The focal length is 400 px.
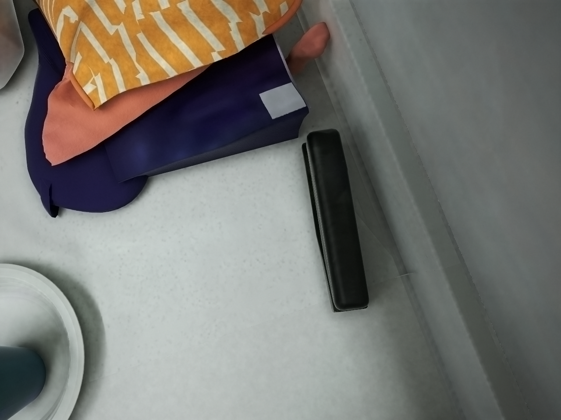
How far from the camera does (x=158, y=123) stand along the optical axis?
1.172ft

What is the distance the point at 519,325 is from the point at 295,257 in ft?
0.629

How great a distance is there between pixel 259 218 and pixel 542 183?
252 mm

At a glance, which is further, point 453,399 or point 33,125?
point 33,125

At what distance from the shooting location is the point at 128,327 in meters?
0.367

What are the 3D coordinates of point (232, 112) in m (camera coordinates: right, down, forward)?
(-0.040, -0.083, 0.338)

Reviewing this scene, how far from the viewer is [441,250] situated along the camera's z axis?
26.5 centimetres

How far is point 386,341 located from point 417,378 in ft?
0.125

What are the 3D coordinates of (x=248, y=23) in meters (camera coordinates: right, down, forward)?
(-0.026, -0.153, 0.328)

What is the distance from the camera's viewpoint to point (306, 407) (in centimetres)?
34.4

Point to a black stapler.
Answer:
[324, 172]

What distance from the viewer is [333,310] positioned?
1.126 ft

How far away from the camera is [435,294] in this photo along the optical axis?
294 millimetres

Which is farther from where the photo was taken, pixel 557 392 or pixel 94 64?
pixel 94 64

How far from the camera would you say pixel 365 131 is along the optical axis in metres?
0.332

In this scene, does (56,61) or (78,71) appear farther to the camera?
(56,61)

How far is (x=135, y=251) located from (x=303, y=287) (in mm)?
163

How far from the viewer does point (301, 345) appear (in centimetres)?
35.3
